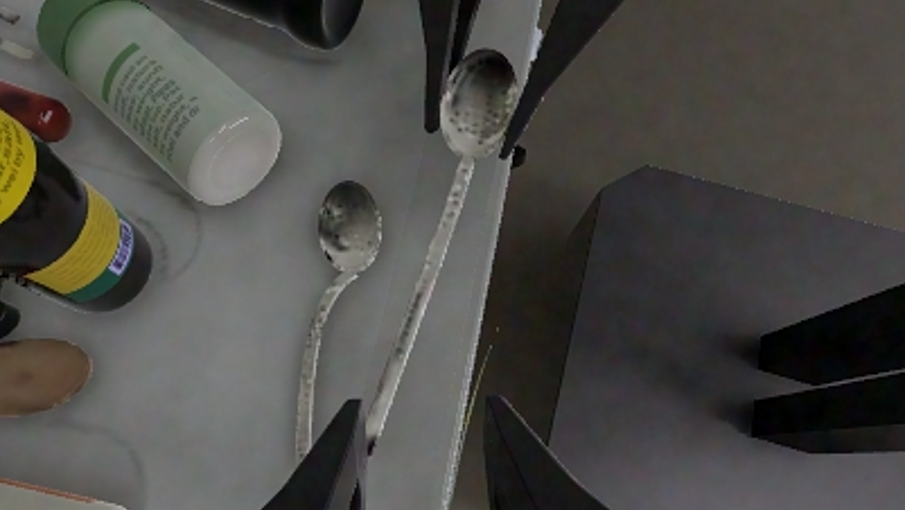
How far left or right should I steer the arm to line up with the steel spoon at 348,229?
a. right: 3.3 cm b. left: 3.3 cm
b
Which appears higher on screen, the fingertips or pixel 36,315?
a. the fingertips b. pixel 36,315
b
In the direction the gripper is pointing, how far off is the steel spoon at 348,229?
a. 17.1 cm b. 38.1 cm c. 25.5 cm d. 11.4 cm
a
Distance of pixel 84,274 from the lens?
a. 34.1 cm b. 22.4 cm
b
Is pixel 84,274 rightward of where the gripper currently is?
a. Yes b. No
b
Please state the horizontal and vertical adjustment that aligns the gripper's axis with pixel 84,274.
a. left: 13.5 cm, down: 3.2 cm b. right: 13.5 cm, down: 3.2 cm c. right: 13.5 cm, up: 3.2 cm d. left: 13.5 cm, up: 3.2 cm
a
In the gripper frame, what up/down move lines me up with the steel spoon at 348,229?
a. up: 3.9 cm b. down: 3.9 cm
b
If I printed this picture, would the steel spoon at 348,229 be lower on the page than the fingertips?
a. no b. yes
a
